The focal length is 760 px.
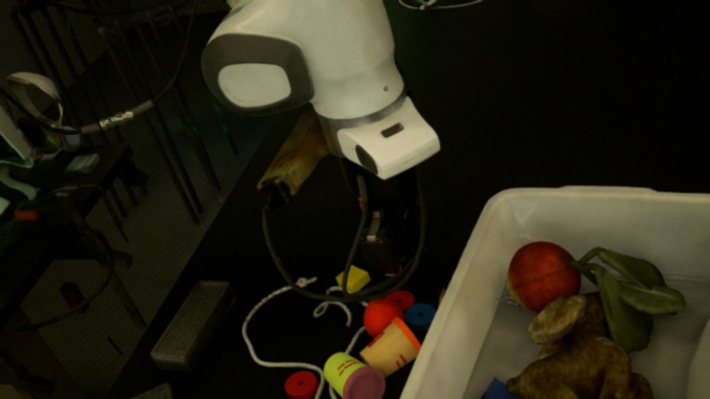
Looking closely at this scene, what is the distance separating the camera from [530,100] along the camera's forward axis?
3.872 ft

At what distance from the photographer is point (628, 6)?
4.419ft

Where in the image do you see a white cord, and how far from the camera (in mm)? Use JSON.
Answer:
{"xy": [244, 332], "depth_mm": 912}

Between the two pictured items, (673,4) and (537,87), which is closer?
(537,87)

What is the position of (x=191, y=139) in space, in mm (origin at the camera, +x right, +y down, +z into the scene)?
(-518, -192, 2409)

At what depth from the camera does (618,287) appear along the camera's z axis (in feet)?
2.47

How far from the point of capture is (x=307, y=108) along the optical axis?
1344 millimetres

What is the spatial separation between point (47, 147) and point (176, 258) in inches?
48.77

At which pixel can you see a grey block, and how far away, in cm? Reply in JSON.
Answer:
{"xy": [216, 298], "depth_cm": 94.2}

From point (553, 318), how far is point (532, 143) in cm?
40.3

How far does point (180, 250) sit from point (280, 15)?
182.0 centimetres

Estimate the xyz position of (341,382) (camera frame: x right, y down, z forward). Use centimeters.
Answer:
(-1.4, 18.6, 76.7)

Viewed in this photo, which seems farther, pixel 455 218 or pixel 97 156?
pixel 97 156

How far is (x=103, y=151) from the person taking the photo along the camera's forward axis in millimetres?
1188

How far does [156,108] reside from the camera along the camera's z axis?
229.0cm

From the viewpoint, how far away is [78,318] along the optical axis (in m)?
2.24

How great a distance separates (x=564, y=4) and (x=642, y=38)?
216 mm

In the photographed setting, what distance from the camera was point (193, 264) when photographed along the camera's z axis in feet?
3.47

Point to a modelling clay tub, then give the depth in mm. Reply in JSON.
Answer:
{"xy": [336, 368], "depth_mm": 783}

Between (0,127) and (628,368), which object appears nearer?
(628,368)
